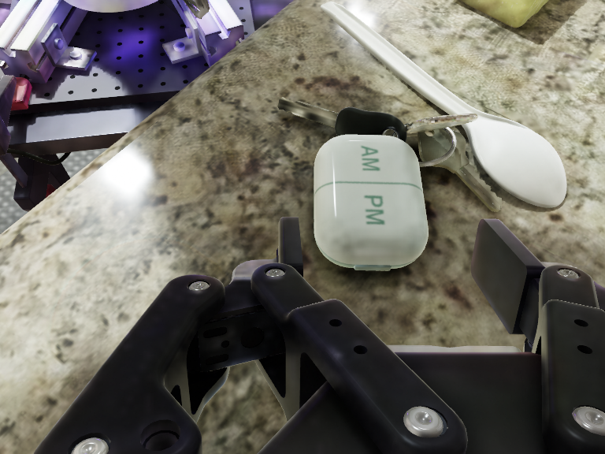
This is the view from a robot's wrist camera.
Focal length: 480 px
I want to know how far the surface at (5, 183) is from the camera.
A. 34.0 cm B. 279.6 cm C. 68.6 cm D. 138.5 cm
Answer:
D. 138.5 cm
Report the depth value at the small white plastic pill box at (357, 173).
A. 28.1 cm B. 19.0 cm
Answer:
B. 19.0 cm
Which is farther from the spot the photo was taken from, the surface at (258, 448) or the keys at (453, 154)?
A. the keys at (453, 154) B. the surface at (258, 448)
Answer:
A. the keys at (453, 154)
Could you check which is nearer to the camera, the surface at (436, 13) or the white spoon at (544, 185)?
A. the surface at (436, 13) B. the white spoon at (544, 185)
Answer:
B. the white spoon at (544, 185)
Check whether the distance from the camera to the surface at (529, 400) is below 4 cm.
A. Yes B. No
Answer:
B. No
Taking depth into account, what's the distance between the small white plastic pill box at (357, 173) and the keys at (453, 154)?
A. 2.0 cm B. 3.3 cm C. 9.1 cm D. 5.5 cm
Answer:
D. 5.5 cm
